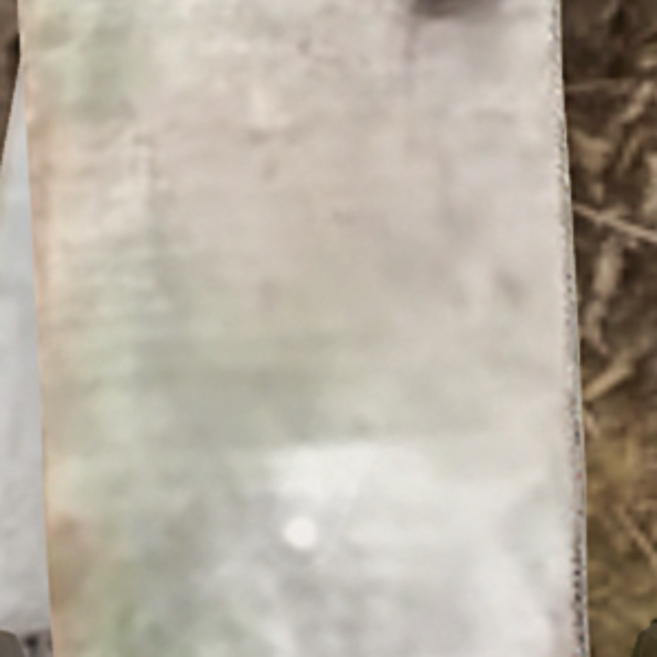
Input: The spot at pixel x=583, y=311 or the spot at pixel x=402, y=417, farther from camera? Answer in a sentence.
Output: Out of the spot at pixel x=583, y=311 and the spot at pixel x=402, y=417, the one further from the camera is the spot at pixel x=583, y=311.
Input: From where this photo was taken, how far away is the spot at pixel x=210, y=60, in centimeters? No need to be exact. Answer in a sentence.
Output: The spot at pixel x=210, y=60 lies at roughly 13 cm from the camera.
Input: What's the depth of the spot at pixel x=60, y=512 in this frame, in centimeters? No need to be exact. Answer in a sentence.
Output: Relative to the camera, the spot at pixel x=60, y=512 sits at a depth of 12 cm.
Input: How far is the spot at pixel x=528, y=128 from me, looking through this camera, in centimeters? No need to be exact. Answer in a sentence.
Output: The camera is separated from the spot at pixel x=528, y=128 by 13 cm.
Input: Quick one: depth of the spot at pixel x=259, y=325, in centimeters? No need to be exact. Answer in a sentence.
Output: In camera coordinates, the spot at pixel x=259, y=325 has a depth of 13 cm.
